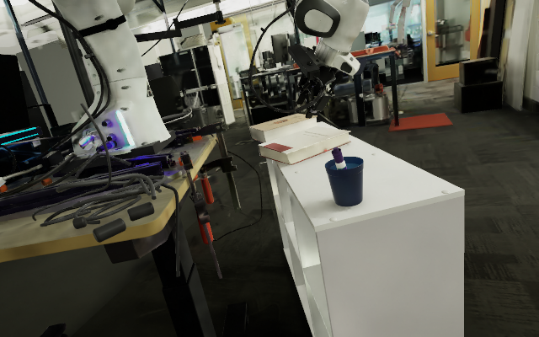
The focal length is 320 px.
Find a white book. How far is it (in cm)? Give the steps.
Pixel: (324, 138)
Opposite edges: (266, 157), (350, 130)
Apparent span = sqrt((350 - 266)^2 + (157 - 130)^2) = 88 px
Real span ≈ 28.4 cm
Depth = focal length * real span / apparent span = 320 * 28.4 / 88 = 103.3 cm
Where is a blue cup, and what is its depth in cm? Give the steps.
Pixel: (349, 189)
Opposite edges: (329, 181), (362, 181)
Apparent span = 362 - 329 = 33 px
Real span ≈ 6.3 cm
Depth = focal length * real span / apparent span = 320 * 6.3 / 33 = 61.1 cm
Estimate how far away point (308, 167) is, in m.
0.89
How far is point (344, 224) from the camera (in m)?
0.58
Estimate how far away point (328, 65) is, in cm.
85.1
